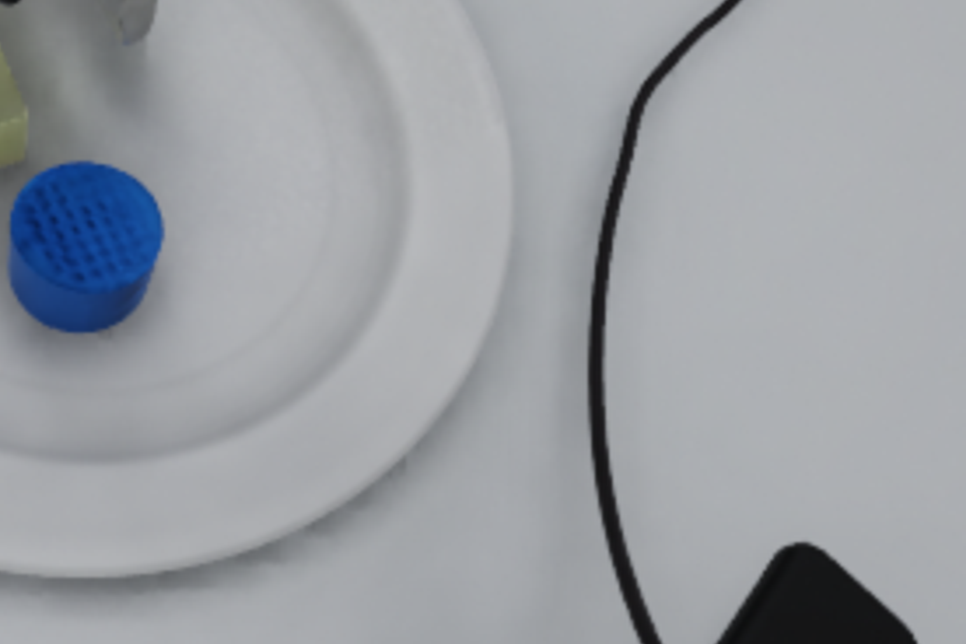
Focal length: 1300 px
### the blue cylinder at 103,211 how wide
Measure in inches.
1.0 inches

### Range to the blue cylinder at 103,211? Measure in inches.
9.1 inches

